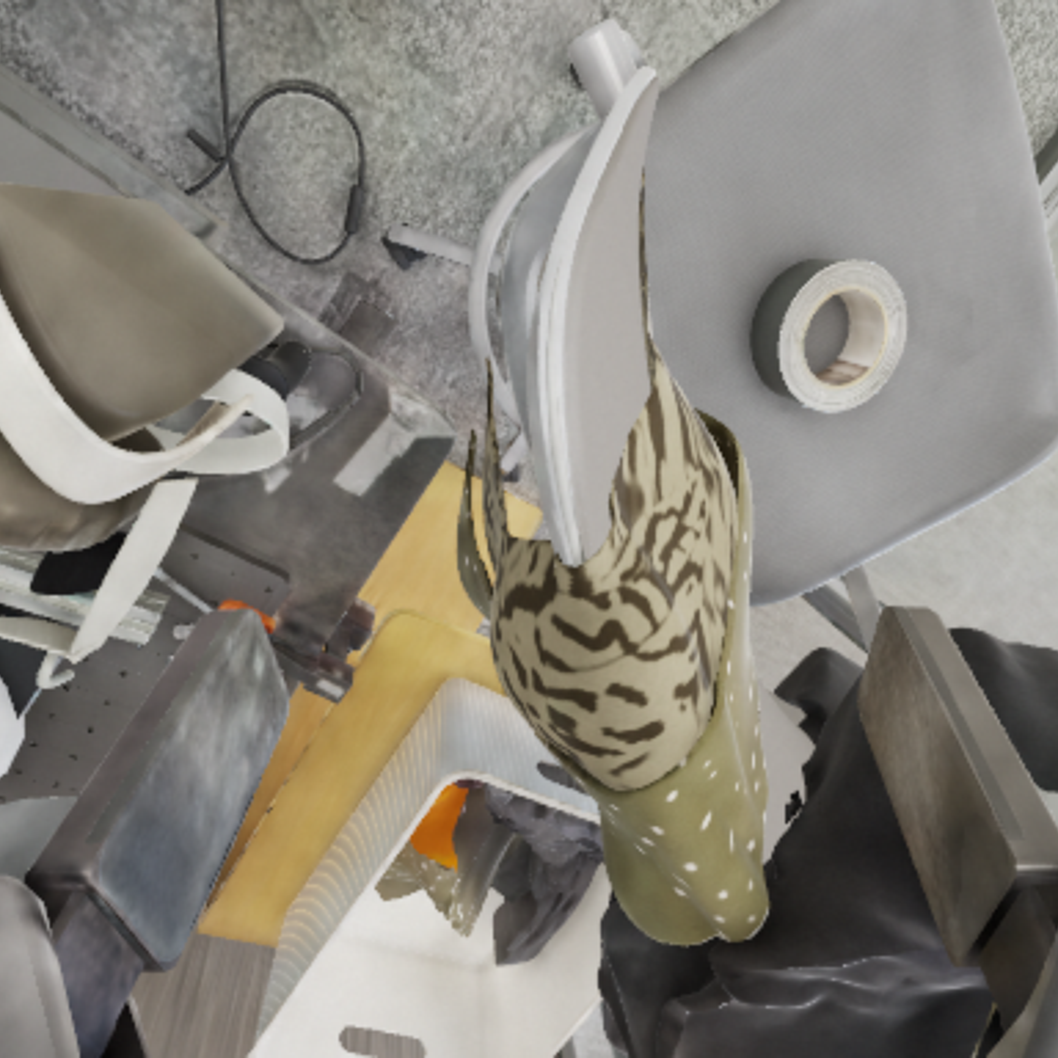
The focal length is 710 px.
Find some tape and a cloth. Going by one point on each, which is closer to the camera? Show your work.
Tape: pixel (814, 287), depth ≈ 55.8 cm
Cloth: pixel (654, 604), depth ≈ 18.9 cm
Compare the depths: 18.9 < 55.8
Closer to the camera: cloth
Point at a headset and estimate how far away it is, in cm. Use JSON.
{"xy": [20, 425], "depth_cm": 25.7}
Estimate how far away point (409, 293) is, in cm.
123.3
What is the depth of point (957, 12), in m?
0.570
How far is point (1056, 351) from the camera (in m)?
0.721
